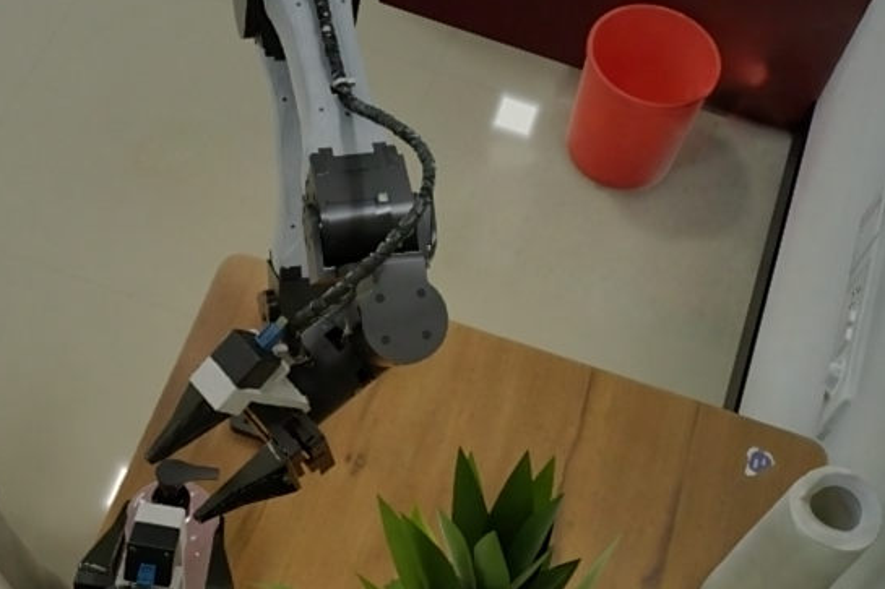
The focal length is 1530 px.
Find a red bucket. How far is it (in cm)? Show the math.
Position in the image: (625, 55)
Edges: (591, 181), (676, 11)
Span in the image = sqrt((676 - 591)**2 + (181 - 11)**2) = 190 px
Actual span ~ 29.1 cm
Depth = focal length * actual span / span in the image = 1530 * 29.1 / 190 = 234.3 cm
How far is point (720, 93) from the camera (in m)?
2.533
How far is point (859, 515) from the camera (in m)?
1.178
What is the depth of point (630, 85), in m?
2.506
